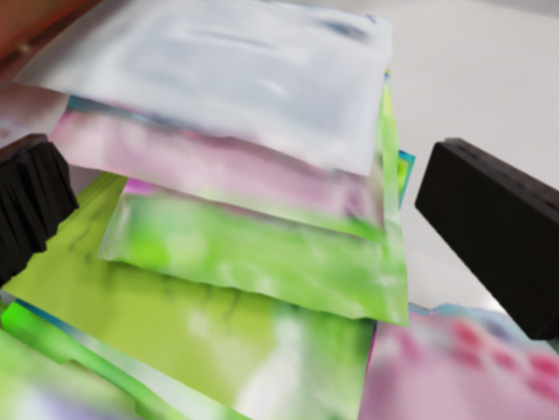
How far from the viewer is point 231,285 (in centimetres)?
8.2

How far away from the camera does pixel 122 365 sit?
0.090m

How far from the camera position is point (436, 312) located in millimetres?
122

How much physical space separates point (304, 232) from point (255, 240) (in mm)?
14

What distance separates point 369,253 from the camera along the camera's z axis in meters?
0.090

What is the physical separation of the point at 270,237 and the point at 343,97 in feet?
0.160

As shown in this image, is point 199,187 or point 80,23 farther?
point 80,23

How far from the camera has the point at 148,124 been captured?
9.7 cm

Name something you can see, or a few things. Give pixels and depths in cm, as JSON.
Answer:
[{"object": "silvery-white packet", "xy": [244, 56], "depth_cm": 10.1}]

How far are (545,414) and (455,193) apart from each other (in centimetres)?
8.7

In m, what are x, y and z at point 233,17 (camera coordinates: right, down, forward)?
(-0.018, -0.066, 0.118)

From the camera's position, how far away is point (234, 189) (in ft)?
0.295

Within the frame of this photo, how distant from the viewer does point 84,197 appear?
10.5cm

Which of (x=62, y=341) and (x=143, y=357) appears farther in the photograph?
(x=62, y=341)

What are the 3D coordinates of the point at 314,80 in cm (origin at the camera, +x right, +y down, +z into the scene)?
(0.9, -3.8, 10.2)

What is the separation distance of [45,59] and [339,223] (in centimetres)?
10.7

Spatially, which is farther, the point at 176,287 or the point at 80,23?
the point at 80,23

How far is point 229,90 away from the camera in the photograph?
0.094 meters
